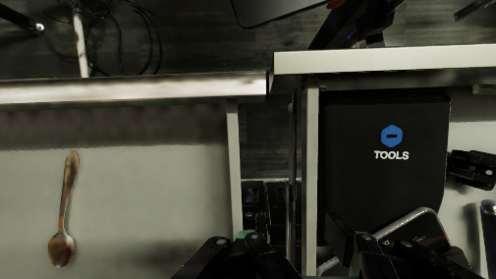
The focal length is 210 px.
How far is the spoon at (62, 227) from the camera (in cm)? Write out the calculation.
True span ≈ 14.7 cm
Edges: (60, 268), (66, 158)
Span in the image = √((66 − 60)² + (268 − 158)²) = 110 px
Depth = focal length × true span / span in the image = 210 × 14.7 / 110 = 28.1 cm
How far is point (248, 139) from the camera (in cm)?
103.5
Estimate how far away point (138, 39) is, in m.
0.97
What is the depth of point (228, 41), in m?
0.96
